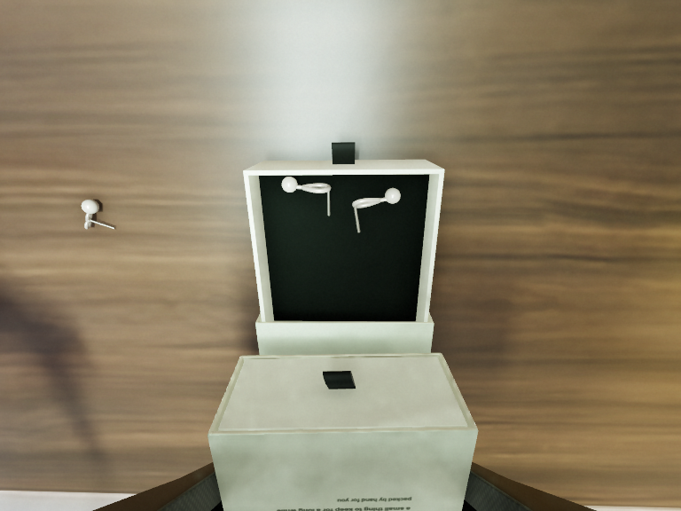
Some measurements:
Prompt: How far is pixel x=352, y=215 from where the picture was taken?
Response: 13.6 centimeters

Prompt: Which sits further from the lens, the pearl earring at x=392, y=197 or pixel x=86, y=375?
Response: pixel x=86, y=375

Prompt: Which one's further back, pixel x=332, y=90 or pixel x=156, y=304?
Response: pixel x=156, y=304

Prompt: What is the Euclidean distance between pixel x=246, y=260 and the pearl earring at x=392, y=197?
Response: 8.4 centimeters

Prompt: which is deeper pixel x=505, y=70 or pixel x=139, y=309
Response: pixel x=139, y=309

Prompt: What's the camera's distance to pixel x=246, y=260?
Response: 16.7 centimeters

